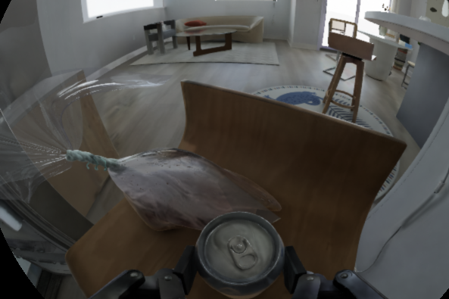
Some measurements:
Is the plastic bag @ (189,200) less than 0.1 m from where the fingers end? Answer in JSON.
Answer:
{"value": true}
